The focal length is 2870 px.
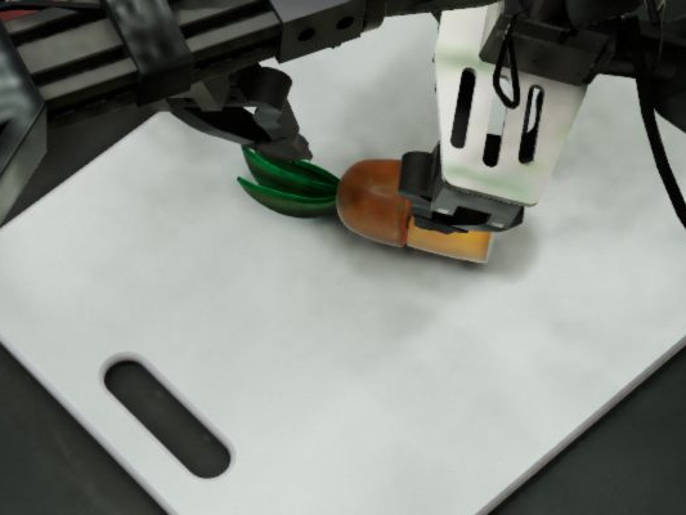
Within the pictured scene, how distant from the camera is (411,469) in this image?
4.447ft

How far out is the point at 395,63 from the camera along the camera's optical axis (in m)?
1.480

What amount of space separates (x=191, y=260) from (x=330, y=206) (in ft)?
0.242

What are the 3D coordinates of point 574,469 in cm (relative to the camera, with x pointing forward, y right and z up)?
(136.2, 11.0, -10.1)

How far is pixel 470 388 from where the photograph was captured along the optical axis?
1.378 m

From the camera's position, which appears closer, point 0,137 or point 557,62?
point 0,137

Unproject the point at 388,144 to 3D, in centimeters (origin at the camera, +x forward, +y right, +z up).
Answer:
(145.3, 2.3, 5.7)

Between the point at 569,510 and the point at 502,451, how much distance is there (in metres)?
0.042

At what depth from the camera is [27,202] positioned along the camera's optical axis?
4.740 ft

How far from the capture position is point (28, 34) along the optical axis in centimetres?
105.2

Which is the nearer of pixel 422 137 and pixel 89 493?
pixel 89 493

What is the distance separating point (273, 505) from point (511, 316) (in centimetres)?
15.4

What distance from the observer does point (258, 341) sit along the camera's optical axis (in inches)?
54.84

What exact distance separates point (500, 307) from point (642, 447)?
0.100 meters

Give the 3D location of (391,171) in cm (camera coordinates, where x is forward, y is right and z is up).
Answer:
(139.5, 2.4, 4.2)

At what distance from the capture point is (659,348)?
1389 millimetres

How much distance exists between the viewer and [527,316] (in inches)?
55.09

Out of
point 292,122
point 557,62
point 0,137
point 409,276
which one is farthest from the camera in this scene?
point 409,276

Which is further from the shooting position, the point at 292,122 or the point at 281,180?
the point at 281,180

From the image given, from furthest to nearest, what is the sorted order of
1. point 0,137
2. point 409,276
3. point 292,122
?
point 409,276
point 292,122
point 0,137

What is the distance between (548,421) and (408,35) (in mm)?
237

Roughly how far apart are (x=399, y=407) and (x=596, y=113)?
199 mm

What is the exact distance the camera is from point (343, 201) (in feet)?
4.593
